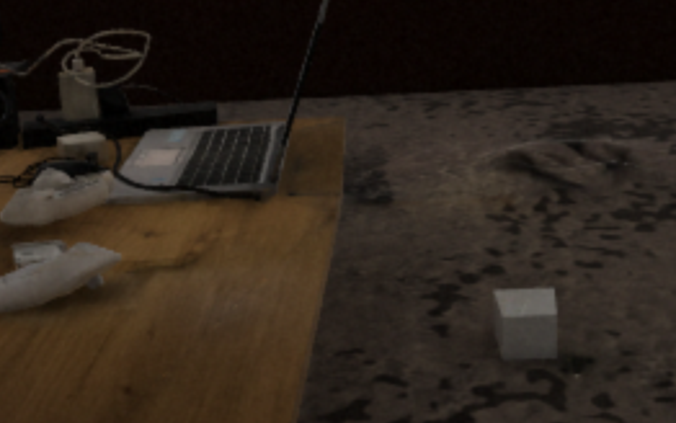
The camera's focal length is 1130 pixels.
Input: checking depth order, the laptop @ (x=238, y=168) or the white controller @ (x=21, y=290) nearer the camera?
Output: the white controller
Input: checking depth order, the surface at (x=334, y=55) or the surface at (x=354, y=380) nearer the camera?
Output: the surface at (x=354, y=380)
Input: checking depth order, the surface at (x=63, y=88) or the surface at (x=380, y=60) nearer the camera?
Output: the surface at (x=63, y=88)
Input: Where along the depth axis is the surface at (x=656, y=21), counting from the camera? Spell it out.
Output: two hundred sixty-four centimetres
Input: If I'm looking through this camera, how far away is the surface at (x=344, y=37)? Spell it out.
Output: two hundred sixty-nine centimetres
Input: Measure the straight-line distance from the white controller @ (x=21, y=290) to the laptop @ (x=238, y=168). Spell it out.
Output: forty-four centimetres
